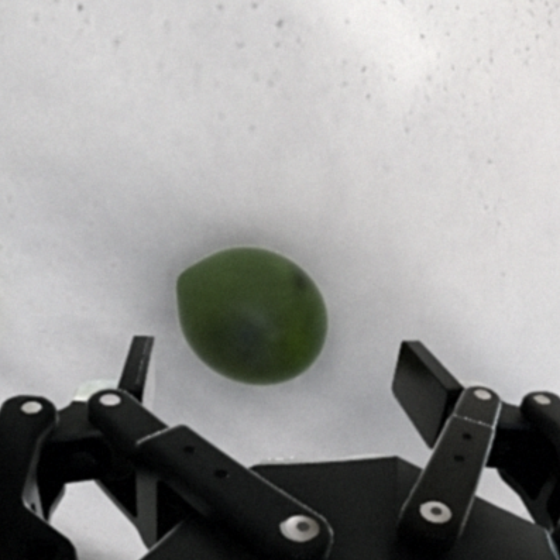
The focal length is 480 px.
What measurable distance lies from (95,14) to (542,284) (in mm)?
275

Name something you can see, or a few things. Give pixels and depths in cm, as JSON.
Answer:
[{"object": "green lime", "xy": [254, 318], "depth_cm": 17.3}]

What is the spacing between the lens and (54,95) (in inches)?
6.82

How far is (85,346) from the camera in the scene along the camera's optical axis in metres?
0.230

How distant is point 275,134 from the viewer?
0.647 ft

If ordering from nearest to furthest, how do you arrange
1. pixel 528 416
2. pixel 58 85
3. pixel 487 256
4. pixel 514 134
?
1. pixel 528 416
2. pixel 58 85
3. pixel 514 134
4. pixel 487 256

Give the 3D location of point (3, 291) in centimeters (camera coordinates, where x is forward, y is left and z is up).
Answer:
(20.9, 13.7, -0.8)

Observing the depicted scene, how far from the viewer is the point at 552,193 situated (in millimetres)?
233

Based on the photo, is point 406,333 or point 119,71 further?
point 406,333

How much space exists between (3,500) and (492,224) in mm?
241

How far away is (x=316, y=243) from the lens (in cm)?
22.4

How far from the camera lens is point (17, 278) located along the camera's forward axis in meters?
0.208

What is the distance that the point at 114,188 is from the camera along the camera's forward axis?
0.196 metres

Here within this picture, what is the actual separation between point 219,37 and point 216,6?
0.043ft

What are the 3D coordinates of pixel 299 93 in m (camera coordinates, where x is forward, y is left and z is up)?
(0.191, -0.010, 0.078)

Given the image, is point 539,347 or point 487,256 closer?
point 487,256

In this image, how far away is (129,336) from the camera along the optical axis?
23.1 centimetres

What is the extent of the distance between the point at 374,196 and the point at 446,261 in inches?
2.23
